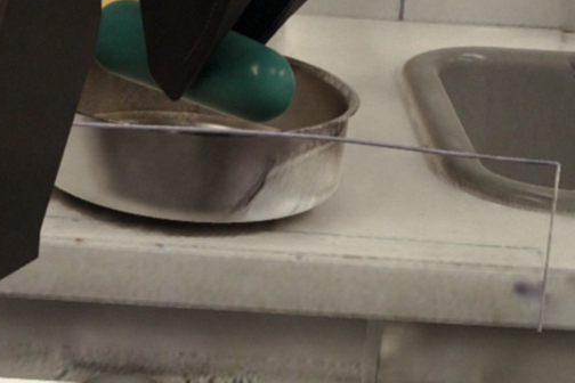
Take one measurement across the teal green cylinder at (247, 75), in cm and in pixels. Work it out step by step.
Actual span ≈ 2.3 cm
Edges: (228, 116), (262, 43)
Span in the image = √((262 − 228)² + (116 − 43)²) = 81 px
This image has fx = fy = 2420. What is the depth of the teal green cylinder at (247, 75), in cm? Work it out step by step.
Distance from the camera = focal length × actual span / span in the image = 2420 × 2.3 / 81 = 68.7 cm
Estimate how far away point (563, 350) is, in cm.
69.0
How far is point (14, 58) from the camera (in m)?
0.37
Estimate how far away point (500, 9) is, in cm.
93.8
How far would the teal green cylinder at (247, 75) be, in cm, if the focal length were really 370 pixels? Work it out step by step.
Distance from the camera = focal length × actual span / span in the image = 370 × 2.3 / 81 = 10.5 cm
